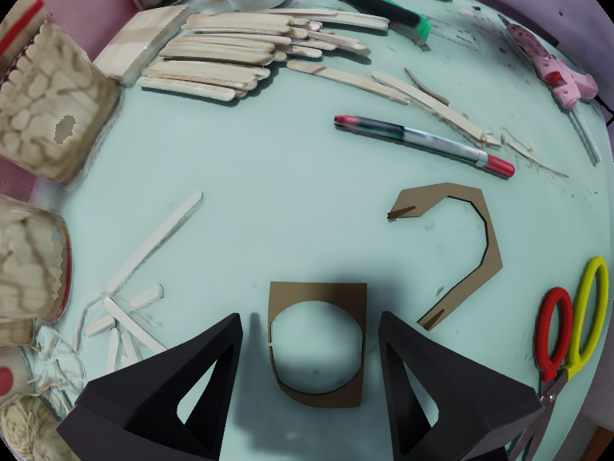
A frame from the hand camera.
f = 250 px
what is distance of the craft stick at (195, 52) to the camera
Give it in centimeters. 15.3 cm
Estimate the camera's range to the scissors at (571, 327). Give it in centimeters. 9.7 cm
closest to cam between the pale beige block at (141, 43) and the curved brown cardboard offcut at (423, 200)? The curved brown cardboard offcut
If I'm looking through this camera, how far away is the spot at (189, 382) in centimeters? 6.0 cm
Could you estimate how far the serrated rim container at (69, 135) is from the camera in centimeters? 13.7 cm
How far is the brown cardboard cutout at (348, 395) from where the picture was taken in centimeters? 11.4 cm
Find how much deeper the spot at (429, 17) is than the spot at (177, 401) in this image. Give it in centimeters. 10.8 cm
